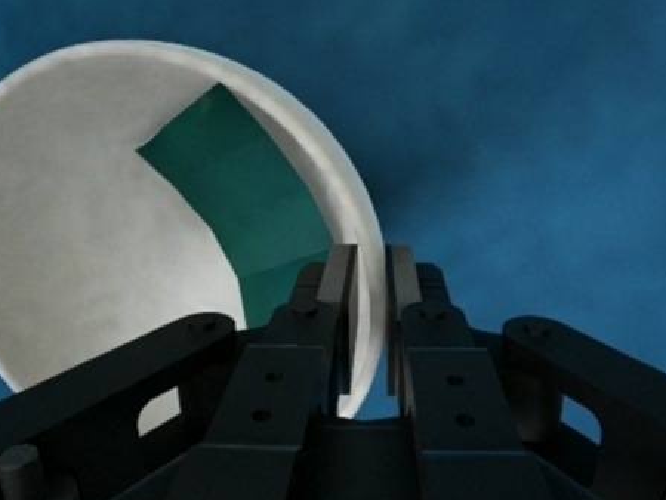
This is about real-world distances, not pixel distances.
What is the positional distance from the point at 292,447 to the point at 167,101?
129mm

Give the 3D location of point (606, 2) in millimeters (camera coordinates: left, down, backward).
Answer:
(-78, -71, -175)

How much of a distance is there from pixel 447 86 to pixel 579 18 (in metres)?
0.04

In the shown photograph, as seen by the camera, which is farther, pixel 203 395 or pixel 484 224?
pixel 484 224

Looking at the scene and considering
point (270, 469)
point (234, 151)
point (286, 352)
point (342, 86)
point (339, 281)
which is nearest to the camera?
point (270, 469)

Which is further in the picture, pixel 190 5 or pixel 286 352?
pixel 190 5

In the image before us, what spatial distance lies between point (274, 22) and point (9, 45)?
10.2 centimetres

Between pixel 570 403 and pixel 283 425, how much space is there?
178 mm

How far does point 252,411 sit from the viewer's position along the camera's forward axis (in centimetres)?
7.9

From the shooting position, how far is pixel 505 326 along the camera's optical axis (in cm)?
11.0

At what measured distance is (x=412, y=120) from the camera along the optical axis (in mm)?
201

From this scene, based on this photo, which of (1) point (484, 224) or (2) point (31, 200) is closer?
(2) point (31, 200)

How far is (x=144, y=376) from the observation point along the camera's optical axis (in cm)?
9.7

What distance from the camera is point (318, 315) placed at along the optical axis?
0.379 ft

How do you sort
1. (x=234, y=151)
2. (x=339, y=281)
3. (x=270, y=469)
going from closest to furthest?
(x=270, y=469)
(x=339, y=281)
(x=234, y=151)

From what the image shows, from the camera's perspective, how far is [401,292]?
0.416ft

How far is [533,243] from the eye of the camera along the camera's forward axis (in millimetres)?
206

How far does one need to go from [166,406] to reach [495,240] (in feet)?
0.40

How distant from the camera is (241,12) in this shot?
20.2cm

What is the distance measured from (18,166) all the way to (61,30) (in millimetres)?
71

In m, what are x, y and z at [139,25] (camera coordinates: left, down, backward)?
(0.066, -0.076, -0.212)

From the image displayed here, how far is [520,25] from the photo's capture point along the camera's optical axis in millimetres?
183

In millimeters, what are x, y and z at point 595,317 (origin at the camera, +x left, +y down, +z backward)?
(-90, 23, -210)
